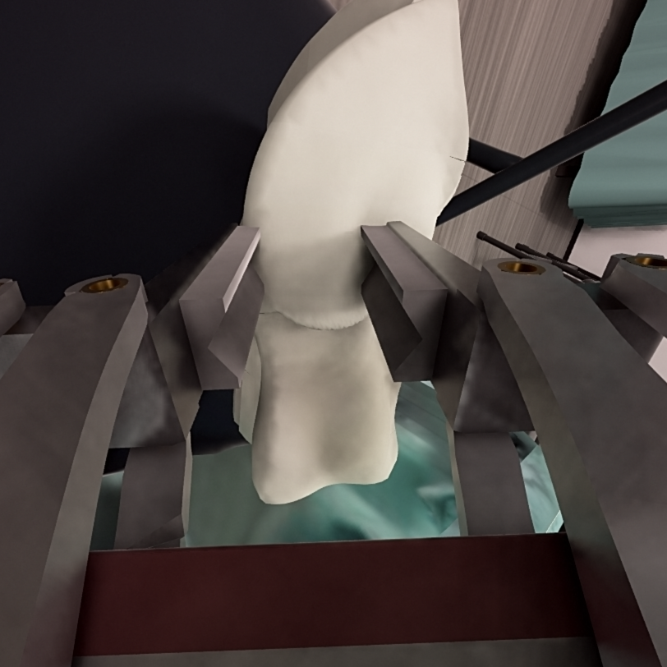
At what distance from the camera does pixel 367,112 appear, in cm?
10.7 centimetres.
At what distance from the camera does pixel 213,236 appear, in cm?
9.6 centimetres.
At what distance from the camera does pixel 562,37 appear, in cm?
134.4 centimetres.
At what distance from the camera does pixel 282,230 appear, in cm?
10.8 centimetres.
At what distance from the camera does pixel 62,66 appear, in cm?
16.9 centimetres.
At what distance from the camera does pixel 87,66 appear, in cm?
17.6 centimetres.
